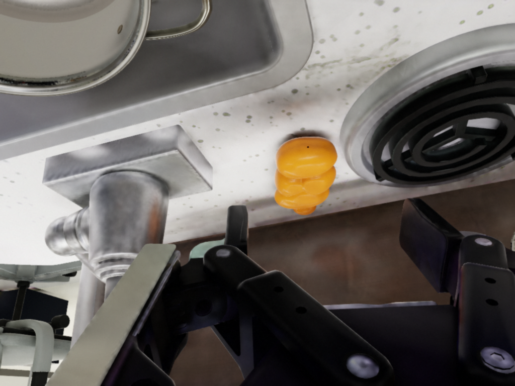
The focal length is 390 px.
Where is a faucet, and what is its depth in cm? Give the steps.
Pixel: (161, 161)
Opposite edges: (75, 221), (199, 150)
Size in the image = √((199 − 75)² + (221 − 150)²) = 143 px
True size ≈ 8.4 cm
Depth = focal length × true size ÷ size in the image = 390 × 8.4 ÷ 143 = 22.9 cm
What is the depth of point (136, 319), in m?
0.085
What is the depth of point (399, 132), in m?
0.223
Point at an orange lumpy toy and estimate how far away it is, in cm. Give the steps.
Pixel: (303, 193)
Opposite edges: (274, 174), (335, 176)
Size in the image = √((335 − 274)² + (176 − 174)²) = 61 px
True size ≈ 3.9 cm
Depth = focal length × true size ÷ size in the image = 390 × 3.9 ÷ 61 = 24.9 cm
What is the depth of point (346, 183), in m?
0.299
